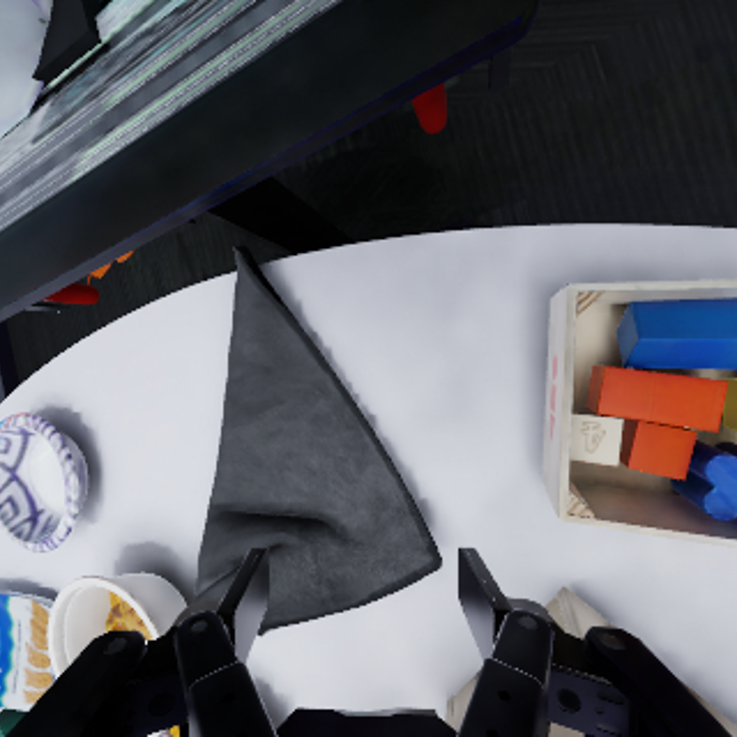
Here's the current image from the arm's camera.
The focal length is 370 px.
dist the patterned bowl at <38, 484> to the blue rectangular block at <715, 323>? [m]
roughly 0.647 m
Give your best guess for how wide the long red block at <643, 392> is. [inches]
Best guess: 1.1 in.
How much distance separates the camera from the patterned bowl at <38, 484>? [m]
The camera is 0.440 m from the patterned bowl at <38, 484>.
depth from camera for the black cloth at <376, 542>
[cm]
Roughly 28.4 cm from the viewpoint.
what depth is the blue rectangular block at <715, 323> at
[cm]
Depth: 19.5 cm.
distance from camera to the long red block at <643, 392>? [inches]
Around 8.3 in.
